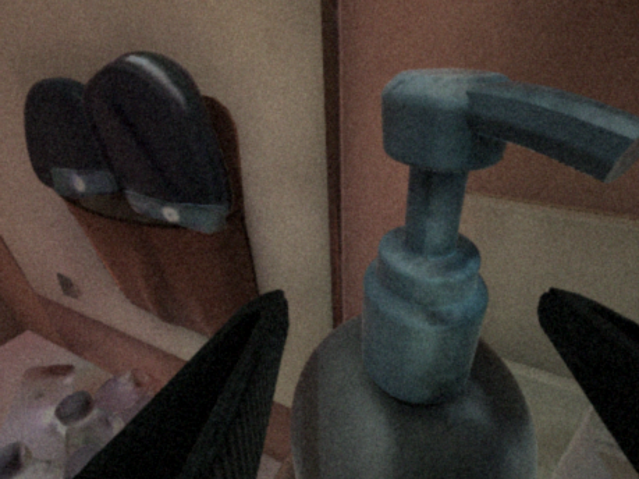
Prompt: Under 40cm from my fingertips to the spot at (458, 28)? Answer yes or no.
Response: Yes.

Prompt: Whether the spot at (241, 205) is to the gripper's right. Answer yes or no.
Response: No.

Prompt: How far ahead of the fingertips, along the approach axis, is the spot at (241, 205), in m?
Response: 0.212m.

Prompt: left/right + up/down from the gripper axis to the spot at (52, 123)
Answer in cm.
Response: 29.2cm to the left and 3.1cm up.

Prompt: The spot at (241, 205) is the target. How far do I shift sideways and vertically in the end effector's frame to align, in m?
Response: 0.117m to the left and 0.038m down.

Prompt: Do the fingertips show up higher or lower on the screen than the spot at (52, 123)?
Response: Lower.

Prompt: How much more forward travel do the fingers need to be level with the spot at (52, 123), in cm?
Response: 24.3cm.

